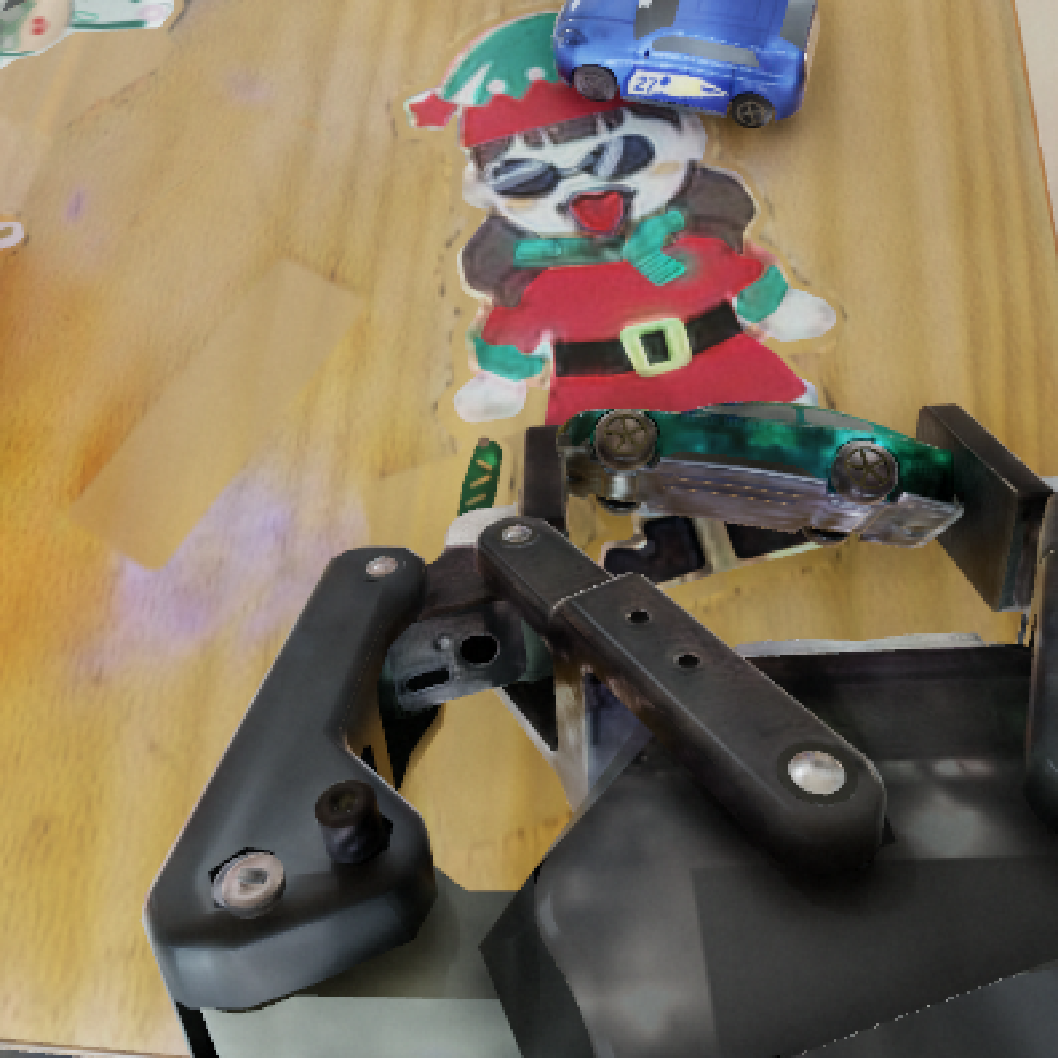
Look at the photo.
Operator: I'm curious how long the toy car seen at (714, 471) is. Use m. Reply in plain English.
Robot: That's around 0.069 m.
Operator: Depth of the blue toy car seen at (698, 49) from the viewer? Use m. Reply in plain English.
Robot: 0.210 m from the camera.
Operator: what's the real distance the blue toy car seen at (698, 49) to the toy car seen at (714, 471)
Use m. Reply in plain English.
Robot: Looks like 0.119 m.
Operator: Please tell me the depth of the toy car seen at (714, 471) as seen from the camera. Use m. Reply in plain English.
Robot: Close to 0.147 m.
